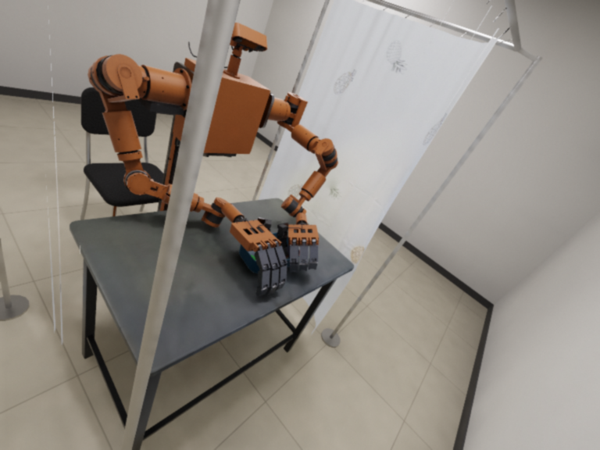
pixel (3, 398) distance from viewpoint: 107.8 cm
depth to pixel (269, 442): 130.6 cm
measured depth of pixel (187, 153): 26.4 cm
